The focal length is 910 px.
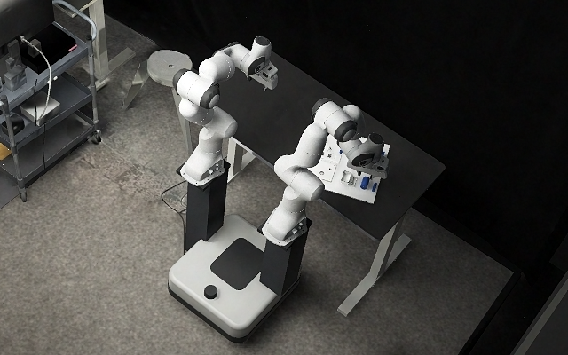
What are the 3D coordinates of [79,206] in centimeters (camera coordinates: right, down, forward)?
(-114.7, 16.2, 510.9)

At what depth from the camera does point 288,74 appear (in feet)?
15.858

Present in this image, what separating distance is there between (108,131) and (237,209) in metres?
0.932

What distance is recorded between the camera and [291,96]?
474.1 centimetres

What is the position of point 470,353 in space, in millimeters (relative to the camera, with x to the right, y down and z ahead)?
(990, 933, 4828)

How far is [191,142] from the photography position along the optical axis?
5367 millimetres

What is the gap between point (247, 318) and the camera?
4.555 meters

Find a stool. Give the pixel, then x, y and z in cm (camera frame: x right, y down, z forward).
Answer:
(168, 66), at (-66.1, -63.6, 520.4)

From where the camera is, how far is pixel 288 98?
186.30 inches

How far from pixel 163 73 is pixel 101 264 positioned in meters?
1.130

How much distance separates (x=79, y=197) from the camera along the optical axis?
16.878 feet

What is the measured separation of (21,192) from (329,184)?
177.5 centimetres

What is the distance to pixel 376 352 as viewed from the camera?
4.770m

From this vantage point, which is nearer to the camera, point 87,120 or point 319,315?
point 319,315

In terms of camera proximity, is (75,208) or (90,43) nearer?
(90,43)

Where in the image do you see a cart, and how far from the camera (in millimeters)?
(62,125), 5338 millimeters

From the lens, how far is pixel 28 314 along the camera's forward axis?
4.682m

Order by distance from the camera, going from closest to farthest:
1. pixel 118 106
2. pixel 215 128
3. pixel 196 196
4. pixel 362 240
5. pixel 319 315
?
1. pixel 215 128
2. pixel 196 196
3. pixel 319 315
4. pixel 362 240
5. pixel 118 106

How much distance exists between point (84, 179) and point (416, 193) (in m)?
1.948
